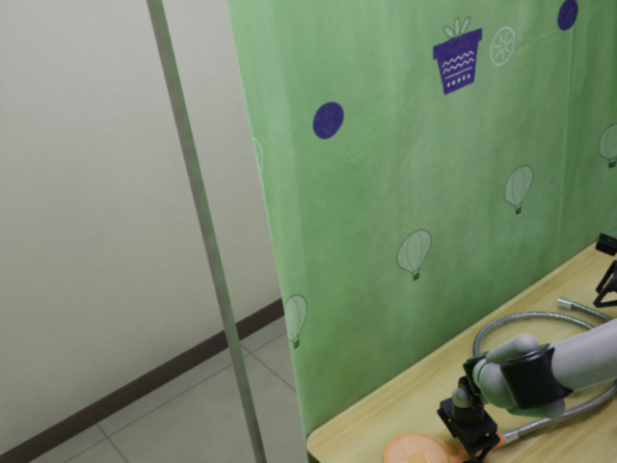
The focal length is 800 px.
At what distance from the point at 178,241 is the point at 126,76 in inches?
24.22

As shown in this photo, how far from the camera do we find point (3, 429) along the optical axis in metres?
2.607

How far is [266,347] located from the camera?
3046 mm

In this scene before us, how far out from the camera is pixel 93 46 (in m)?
2.322

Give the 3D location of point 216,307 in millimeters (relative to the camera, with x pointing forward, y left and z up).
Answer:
(2975, 342, -281)

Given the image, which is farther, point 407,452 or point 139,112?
point 139,112

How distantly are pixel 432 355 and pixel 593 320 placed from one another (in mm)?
381

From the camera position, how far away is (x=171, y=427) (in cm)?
275.5

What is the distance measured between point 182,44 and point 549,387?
1798 mm

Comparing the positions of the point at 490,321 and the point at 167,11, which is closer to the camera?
the point at 490,321

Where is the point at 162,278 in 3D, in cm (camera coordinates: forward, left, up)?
(277.6, 50.5, -16.2)

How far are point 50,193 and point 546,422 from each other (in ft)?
5.165

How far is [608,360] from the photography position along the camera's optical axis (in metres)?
1.010

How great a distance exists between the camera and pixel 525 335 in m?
1.081

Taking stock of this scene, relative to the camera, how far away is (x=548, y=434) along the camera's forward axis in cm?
157.4

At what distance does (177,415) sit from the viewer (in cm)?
280.2
